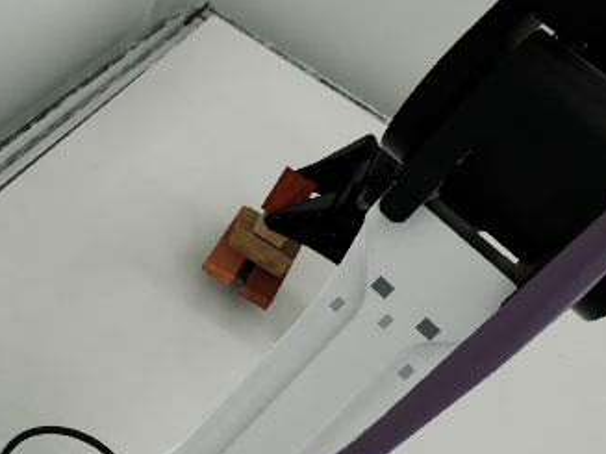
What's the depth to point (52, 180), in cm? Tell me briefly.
Measured from the camera, point (52, 180) is 64.3 centimeters away.

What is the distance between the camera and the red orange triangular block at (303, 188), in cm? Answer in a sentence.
Measured from the camera, the red orange triangular block at (303, 188) is 57.5 centimeters away.

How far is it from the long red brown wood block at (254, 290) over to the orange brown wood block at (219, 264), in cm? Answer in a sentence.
The actual distance between the long red brown wood block at (254, 290) and the orange brown wood block at (219, 264) is close to 3.8 centimeters.

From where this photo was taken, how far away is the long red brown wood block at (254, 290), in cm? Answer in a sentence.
Measured from the camera, the long red brown wood block at (254, 290) is 61.4 centimeters away.

